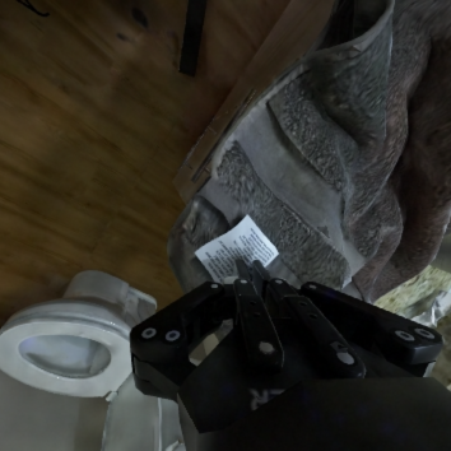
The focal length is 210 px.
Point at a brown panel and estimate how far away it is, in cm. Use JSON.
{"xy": [201, 135], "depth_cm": 64.1}
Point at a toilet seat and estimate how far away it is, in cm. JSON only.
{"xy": [0, 353], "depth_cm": 67.4}
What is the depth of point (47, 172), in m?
0.871
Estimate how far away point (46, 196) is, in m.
0.903
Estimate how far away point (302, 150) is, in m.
0.180
